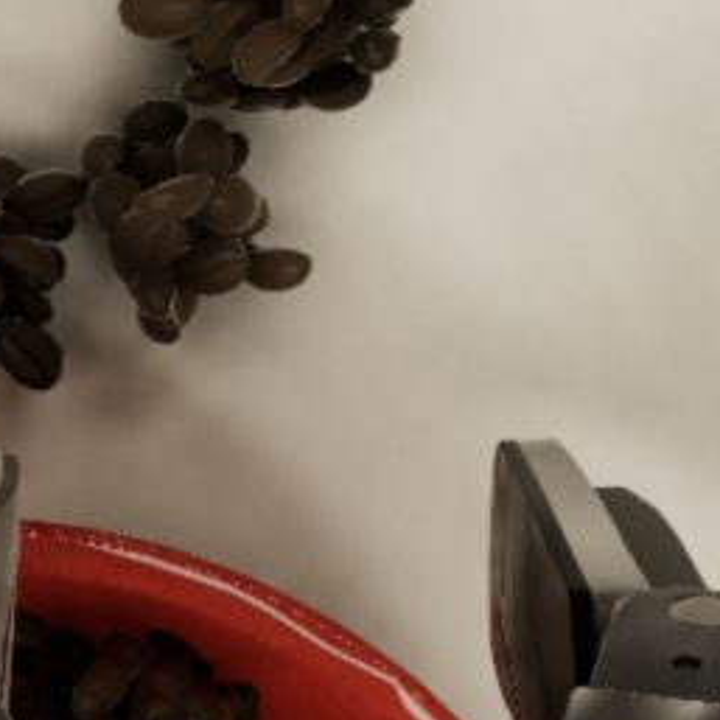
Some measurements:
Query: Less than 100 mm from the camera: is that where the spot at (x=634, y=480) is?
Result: nope
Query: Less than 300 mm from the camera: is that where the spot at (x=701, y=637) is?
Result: yep
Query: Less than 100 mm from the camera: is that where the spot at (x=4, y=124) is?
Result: nope
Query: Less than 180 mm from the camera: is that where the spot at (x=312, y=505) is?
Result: nope
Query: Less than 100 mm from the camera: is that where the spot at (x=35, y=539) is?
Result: nope
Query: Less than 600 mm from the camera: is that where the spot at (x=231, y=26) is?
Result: yep
